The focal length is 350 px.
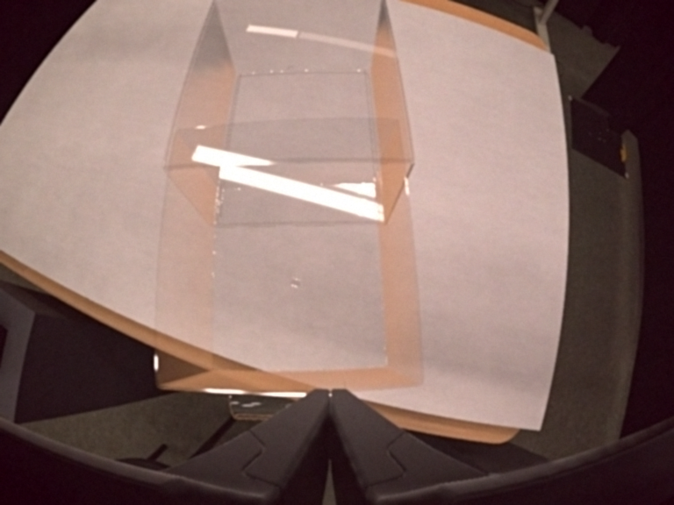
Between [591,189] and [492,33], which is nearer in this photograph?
[492,33]

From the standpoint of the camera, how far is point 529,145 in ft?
1.10

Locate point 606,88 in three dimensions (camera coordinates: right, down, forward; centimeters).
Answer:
(123.1, -75.1, 111.3)

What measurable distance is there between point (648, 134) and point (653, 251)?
0.60m

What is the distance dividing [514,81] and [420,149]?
188 mm

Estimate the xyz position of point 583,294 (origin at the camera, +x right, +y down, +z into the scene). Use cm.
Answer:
(86.7, 14.7, 99.9)

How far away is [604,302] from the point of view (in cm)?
99.3

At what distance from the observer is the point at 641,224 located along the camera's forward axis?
1090 millimetres

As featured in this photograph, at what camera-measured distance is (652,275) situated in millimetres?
922

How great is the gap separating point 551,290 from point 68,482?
1.177 ft

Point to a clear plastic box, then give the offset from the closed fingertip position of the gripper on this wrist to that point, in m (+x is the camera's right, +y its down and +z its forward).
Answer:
(259,153), offset (-0.044, -0.099, 0.111)

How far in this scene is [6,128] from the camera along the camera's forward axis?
33.4 centimetres

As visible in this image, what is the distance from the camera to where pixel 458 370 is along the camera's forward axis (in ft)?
0.89

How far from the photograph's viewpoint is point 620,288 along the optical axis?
1.01 metres

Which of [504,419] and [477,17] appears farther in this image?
[477,17]

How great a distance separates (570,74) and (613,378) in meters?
1.42

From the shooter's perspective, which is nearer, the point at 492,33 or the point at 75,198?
the point at 75,198

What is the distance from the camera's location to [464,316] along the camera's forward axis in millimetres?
283
